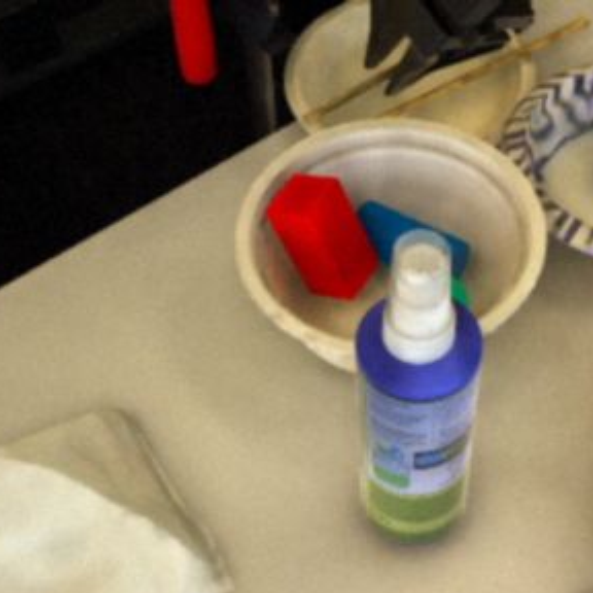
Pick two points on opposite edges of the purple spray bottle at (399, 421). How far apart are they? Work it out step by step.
Physical span ≈ 4.7 cm
Edges: (358, 421), (473, 421)
Span in pixels = 473 - 358 = 115 px
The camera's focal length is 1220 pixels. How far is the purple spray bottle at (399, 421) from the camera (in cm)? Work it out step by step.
Distance = focal length * physical span / span in pixels = 1220 * 4.7 / 115 = 49.9 cm
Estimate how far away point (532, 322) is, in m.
0.650
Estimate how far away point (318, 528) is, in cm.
57.9
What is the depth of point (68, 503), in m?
0.551
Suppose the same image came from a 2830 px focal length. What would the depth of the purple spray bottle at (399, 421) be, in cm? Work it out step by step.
Distance = focal length * physical span / span in pixels = 2830 * 4.7 / 115 = 115.7 cm
